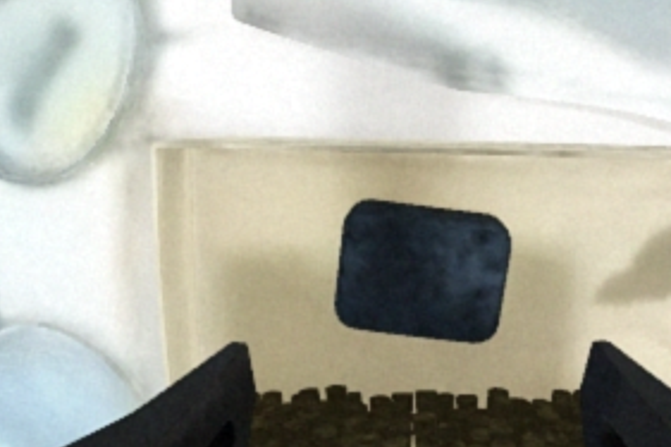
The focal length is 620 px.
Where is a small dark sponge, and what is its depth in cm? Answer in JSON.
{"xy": [402, 252], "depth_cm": 17.2}
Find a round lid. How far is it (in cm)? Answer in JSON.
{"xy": [29, 46], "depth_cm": 19.4}
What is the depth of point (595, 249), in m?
0.197
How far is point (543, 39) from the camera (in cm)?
16.0
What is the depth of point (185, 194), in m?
0.189
